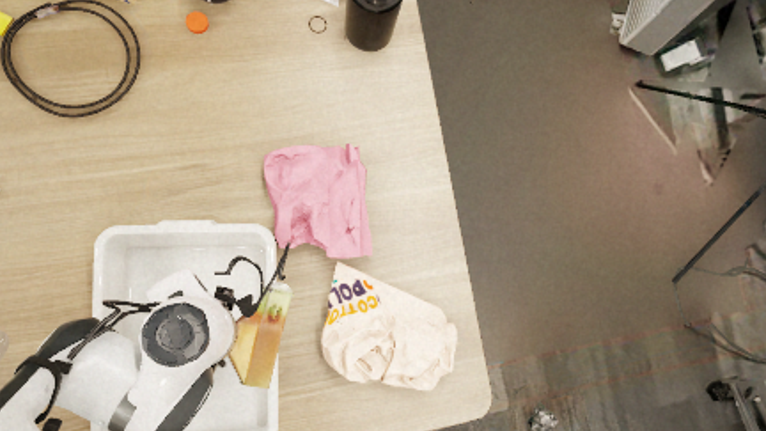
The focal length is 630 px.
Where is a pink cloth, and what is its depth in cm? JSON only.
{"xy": [328, 197], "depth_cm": 110.5}
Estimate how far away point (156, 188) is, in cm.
109.0
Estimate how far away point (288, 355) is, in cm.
110.0
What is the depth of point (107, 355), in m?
0.699
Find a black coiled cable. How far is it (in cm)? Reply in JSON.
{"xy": [25, 18], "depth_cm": 107.2}
